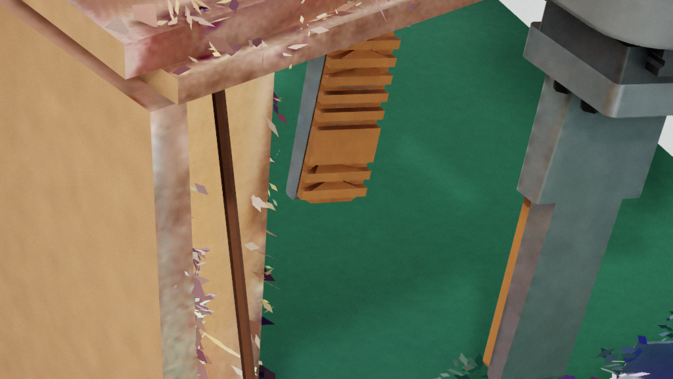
The nearer to the camera, of point (x=181, y=280) and point (x=589, y=102), is point (x=181, y=280).
From where the picture was taken, point (x=389, y=200) is about 0.655 m away.
Going straight from point (x=389, y=200) to point (x=618, y=253) covers 0.066 m.
Between point (x=288, y=43) and point (x=618, y=253), the greater distance from the camera belongs to point (x=618, y=253).
The distance between the lens and point (x=50, y=164) is 0.269 m.
From where the picture was taken, point (x=603, y=131) is about 0.421 m away.
